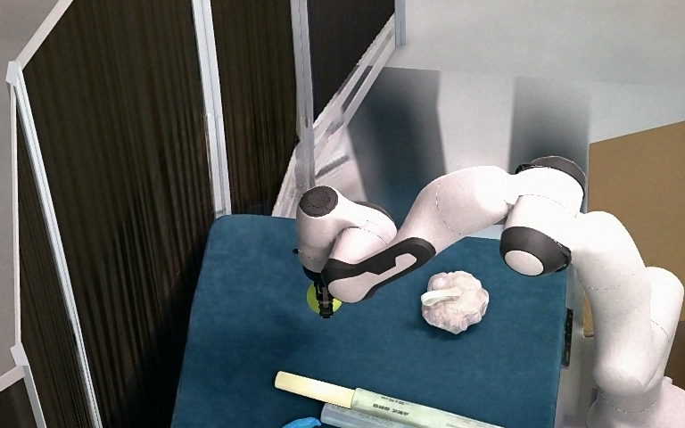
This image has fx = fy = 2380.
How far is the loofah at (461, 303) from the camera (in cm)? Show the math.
Actual span ~ 11.8 cm
Endpoints: (427, 290), (485, 312)
Span in the image = sqrt((485 - 427)**2 + (312 - 290)**2) = 62 px
Depth = focal length * actual span / span in the image = 2380 * 11.8 / 62 = 453.0 cm
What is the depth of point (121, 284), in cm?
448.2
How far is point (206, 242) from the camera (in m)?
4.71
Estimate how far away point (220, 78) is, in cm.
454.4
